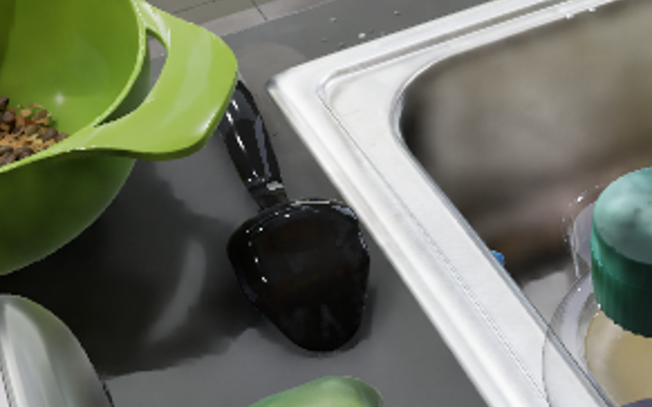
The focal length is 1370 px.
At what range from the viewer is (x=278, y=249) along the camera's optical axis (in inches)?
22.54

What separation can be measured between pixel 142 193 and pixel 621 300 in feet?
1.33

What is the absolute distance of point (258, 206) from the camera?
637 mm

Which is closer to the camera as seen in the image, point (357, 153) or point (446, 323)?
point (446, 323)

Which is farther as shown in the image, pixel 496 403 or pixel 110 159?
pixel 110 159

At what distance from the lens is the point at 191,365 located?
1.857 ft

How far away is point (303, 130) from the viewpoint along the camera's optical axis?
67.1cm

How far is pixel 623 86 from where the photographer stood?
30.13 inches

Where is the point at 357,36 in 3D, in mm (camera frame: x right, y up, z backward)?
(16, 88, -732)

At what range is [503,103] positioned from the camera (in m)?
0.74

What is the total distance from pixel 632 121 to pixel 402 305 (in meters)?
0.26

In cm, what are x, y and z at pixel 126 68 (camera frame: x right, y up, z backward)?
(-9.3, 6.3, -64.6)

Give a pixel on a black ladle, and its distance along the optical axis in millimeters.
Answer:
[294,285], 565 millimeters

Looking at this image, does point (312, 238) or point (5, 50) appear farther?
point (5, 50)

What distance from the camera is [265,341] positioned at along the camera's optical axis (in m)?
0.57

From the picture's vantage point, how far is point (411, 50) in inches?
28.06

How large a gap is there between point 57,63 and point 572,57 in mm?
270

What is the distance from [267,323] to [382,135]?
0.13 metres
